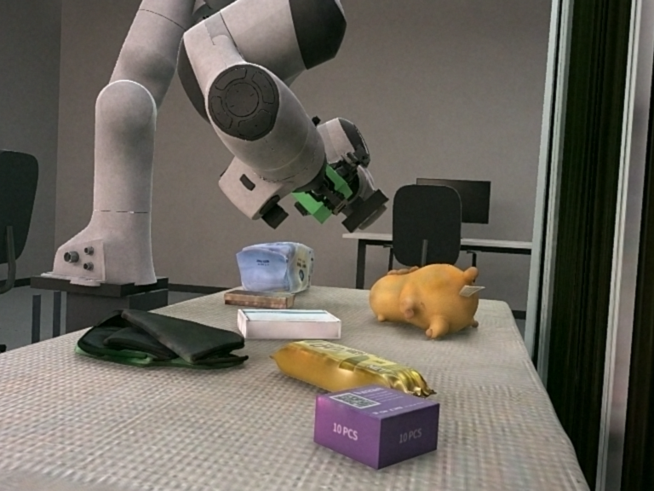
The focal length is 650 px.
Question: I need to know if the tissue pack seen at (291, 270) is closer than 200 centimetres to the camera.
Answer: yes

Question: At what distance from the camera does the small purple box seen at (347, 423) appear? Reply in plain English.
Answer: It's about 46.0 centimetres away.

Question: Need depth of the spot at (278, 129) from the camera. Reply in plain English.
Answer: Roughly 61.3 centimetres.

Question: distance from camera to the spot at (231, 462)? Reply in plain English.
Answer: About 44.2 centimetres from the camera.

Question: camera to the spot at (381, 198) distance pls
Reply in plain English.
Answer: 113.5 centimetres.

